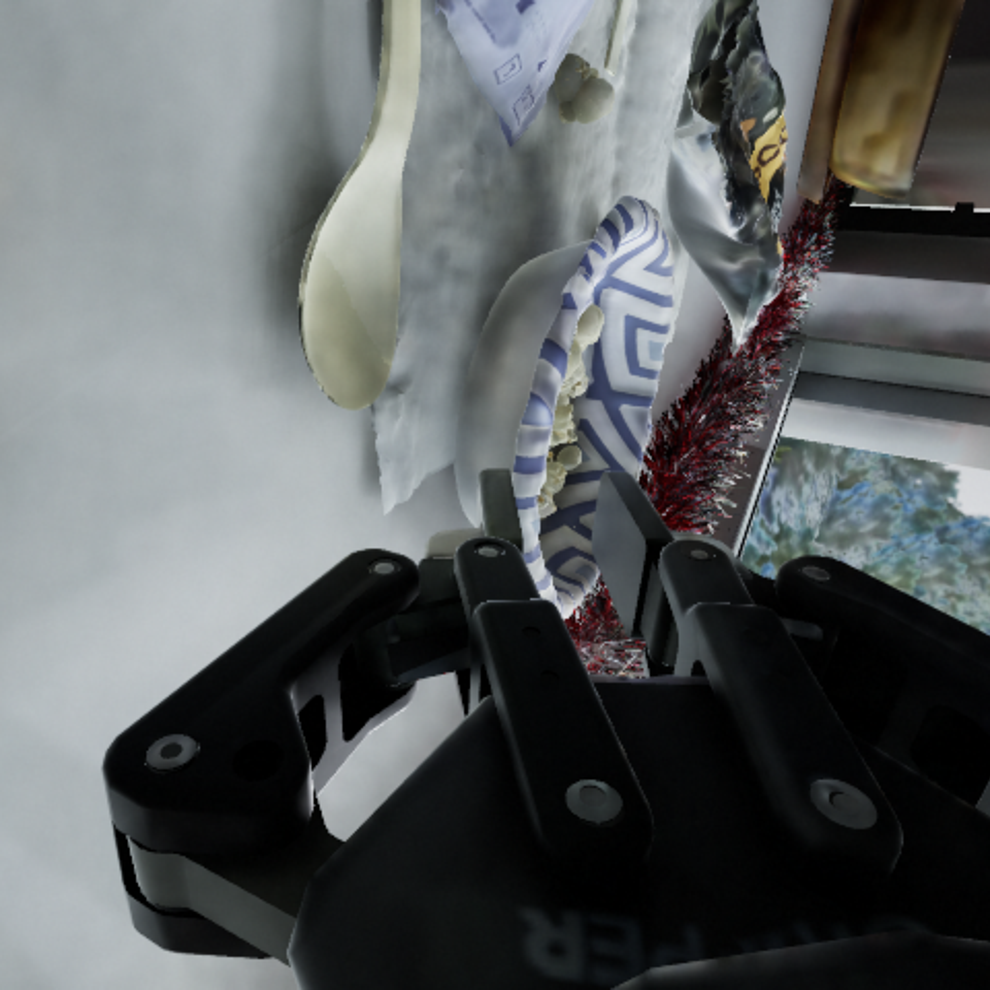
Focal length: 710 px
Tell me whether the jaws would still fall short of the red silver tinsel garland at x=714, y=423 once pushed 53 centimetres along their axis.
no

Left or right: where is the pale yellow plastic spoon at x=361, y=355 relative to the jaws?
left

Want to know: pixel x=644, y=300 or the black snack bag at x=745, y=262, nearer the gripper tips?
pixel x=644, y=300

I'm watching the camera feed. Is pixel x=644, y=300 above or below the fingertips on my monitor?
above

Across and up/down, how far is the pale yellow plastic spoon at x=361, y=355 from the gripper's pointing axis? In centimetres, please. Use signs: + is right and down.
(-4.4, -3.6)

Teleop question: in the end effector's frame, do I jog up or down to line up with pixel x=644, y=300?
up

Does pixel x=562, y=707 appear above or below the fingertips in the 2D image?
below

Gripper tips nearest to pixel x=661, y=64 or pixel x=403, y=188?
pixel x=403, y=188

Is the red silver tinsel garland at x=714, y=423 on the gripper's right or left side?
right

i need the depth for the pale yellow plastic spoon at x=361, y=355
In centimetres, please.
16.0

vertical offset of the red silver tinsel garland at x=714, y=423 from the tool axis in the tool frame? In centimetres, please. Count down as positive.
10.6

